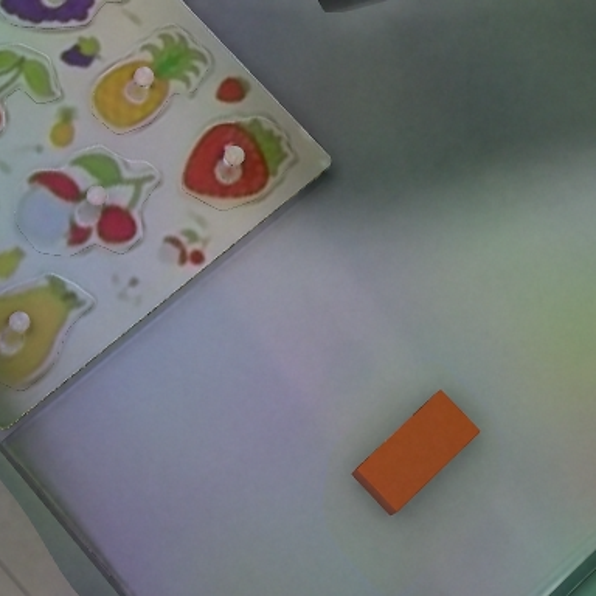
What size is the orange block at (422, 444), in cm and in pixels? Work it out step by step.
True span ~ 6.1 cm
Opposite edges: (370, 496), (460, 409)
Span in pixels = sqrt((460 - 370)**2 + (496 - 409)**2) = 125 px
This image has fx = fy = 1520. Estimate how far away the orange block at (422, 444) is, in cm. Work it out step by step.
Distance from the camera = focal length * true span / span in pixels = 1520 * 6.1 / 125 = 74.2 cm
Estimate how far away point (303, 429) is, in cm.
74.7
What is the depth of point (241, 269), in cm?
76.7
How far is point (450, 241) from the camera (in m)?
0.783
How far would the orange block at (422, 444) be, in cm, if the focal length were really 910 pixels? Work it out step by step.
Distance from the camera = focal length * true span / span in pixels = 910 * 6.1 / 125 = 44.4 cm
